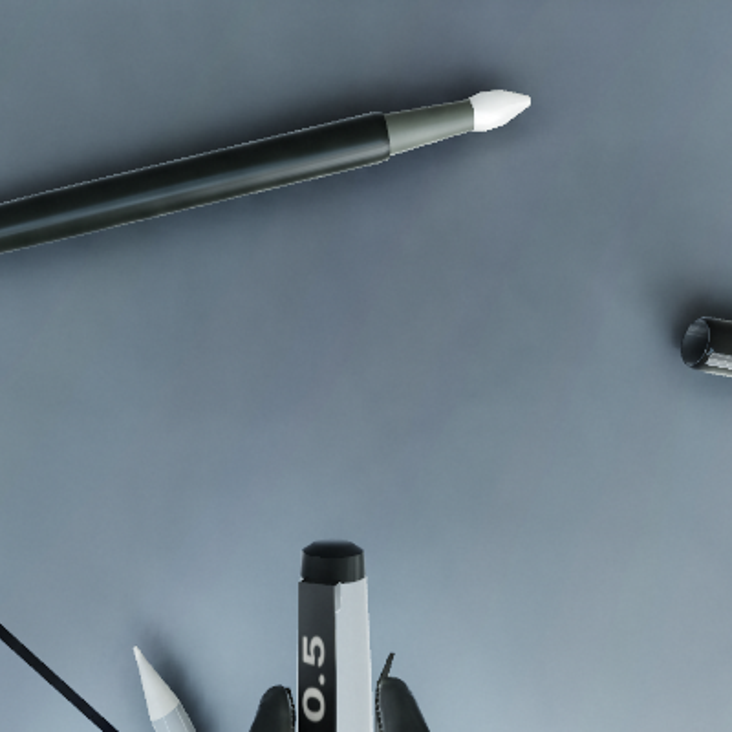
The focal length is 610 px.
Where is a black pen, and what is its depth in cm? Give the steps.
Pixel: (268, 172)
Edges: (226, 148), (238, 197)
Size in the image = √((238 - 226)² + (197 - 148)²) = 50 px
Actual size ≈ 1.1 cm
Depth = focal length × actual size / size in the image = 610 × 1.1 / 50 = 13.4 cm
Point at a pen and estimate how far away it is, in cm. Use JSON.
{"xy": [158, 701], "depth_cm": 13.1}
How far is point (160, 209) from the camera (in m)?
0.135
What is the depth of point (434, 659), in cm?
13.6
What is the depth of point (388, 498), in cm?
13.8
